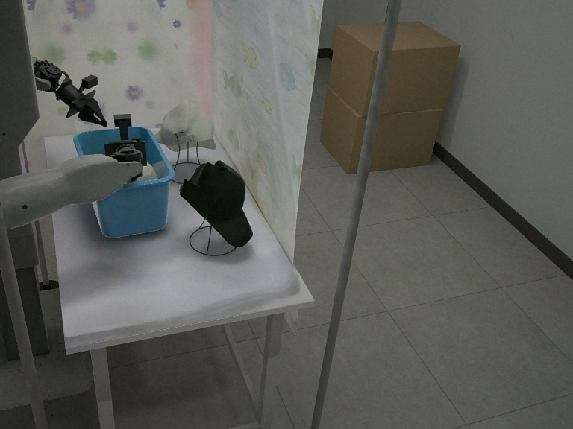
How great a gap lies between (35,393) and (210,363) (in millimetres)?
1033

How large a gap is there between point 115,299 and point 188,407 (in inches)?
31.43

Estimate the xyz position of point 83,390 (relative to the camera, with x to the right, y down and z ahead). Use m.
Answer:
(-0.621, 0.539, 1.865)

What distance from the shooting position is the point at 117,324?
142.5 cm

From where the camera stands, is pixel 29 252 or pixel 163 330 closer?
pixel 163 330

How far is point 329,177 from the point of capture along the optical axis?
11.537ft

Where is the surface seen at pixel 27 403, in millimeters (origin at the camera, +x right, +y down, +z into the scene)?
(-769, 561, 1810)

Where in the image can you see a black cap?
(206, 188)

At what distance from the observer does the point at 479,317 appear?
8.701 feet

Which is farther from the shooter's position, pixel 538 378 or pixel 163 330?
pixel 538 378

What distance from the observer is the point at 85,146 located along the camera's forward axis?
1.811m

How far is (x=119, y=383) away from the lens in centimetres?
219.0

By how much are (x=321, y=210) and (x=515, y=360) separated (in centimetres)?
122.8

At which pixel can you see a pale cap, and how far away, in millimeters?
(182,122), 1810 millimeters

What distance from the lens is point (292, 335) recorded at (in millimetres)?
2463

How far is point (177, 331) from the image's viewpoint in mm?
1444

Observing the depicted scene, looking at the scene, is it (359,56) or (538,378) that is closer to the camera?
(538,378)

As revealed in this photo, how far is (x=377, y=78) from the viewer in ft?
3.872

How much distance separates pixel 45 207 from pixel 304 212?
1.985m
